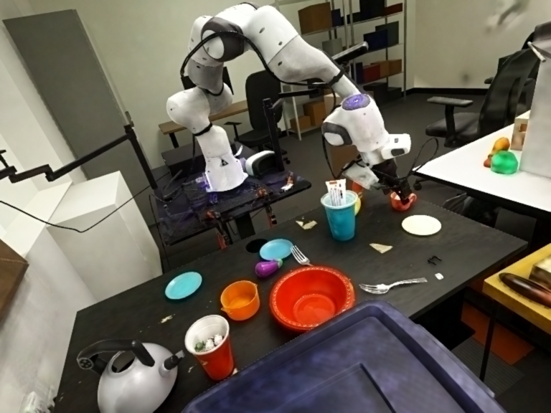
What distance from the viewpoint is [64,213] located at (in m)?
1.556

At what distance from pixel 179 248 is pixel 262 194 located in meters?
1.531

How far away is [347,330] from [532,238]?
100.2 cm

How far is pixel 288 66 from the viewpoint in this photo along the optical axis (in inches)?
28.74

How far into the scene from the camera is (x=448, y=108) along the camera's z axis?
75.28 inches

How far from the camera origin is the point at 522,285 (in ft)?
1.740

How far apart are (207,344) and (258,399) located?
16.3 centimetres

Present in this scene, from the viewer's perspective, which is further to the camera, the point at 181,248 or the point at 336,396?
the point at 181,248

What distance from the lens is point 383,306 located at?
44.1 centimetres

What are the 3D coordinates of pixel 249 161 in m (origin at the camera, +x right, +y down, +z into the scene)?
(-0.119, -0.204, 1.312)

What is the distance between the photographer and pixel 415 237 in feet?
2.524

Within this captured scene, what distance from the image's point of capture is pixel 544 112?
0.988m

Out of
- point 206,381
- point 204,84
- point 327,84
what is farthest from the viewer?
point 204,84

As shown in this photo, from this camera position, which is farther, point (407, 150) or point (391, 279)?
point (407, 150)

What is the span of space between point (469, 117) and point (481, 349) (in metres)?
1.721

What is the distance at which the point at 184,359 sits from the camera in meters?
0.590

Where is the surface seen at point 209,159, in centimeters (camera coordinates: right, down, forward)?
(-25.6, -18.2, 111.5)
